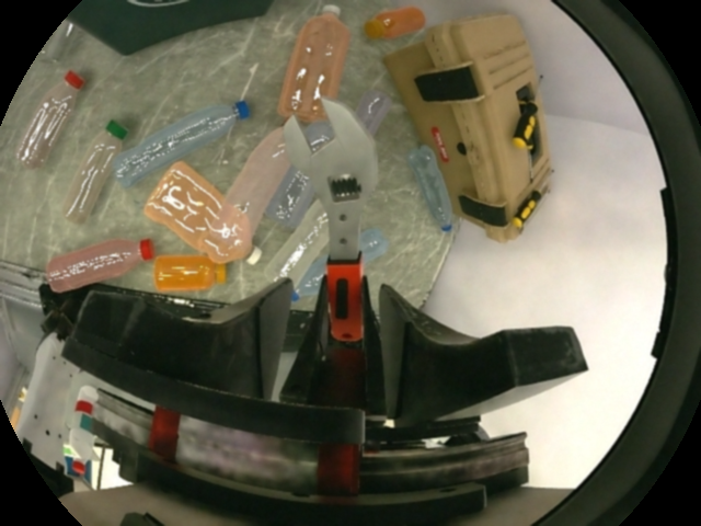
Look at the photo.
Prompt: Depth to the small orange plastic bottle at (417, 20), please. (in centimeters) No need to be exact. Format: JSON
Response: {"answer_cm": 33}

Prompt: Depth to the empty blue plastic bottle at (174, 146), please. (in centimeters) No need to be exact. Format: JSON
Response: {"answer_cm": 27}

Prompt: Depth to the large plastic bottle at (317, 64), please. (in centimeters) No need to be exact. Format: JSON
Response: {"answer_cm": 30}

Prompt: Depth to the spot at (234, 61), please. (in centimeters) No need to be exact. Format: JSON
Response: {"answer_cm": 30}

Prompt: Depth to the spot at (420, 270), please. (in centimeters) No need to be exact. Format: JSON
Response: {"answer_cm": 68}

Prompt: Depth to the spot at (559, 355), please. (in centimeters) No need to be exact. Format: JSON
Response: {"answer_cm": 3}

